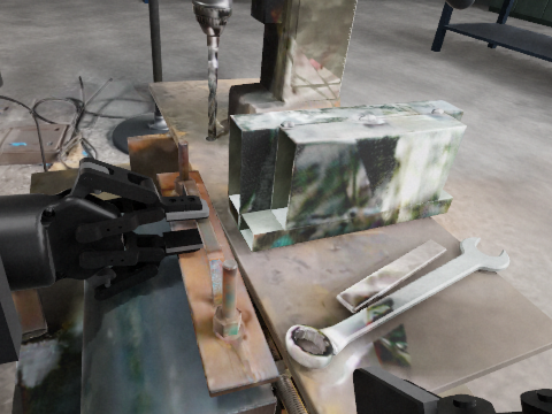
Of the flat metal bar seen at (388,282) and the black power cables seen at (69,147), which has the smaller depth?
The flat metal bar is closest.
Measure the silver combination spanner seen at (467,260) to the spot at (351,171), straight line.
It comes to 153 millimeters.
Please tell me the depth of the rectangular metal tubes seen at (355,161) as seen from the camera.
The depth is 402 millimeters.
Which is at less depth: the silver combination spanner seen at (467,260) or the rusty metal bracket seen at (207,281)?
the rusty metal bracket
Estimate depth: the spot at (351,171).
It's roughly 407 millimeters from the lens.
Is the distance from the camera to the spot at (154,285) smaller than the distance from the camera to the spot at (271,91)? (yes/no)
Yes.
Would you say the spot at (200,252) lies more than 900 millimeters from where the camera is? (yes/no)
No.
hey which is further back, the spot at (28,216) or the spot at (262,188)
The spot at (262,188) is further.
